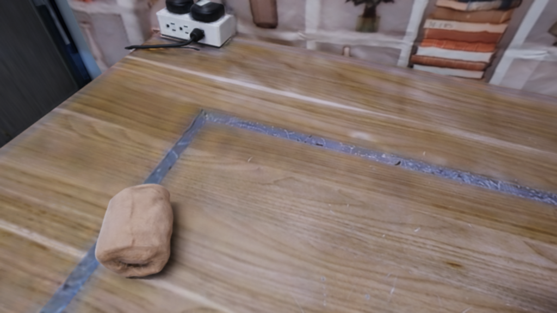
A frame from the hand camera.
What distance is the white power socket box at (205, 24) from the camera at in inches? Round it.
around 22 inches

What is the distance between point (455, 206) and the white power socket box at (205, 24), measured point to point in inches? Round it.
around 21 inches

Point (455, 206) is how far from the camera in inches? Round it.
around 14 inches

Guess how far point (163, 19) is from the lens. Report lengths in inches. Round it.
around 23 inches

Check: point (294, 74) nearer than 29 inches to camera?
yes

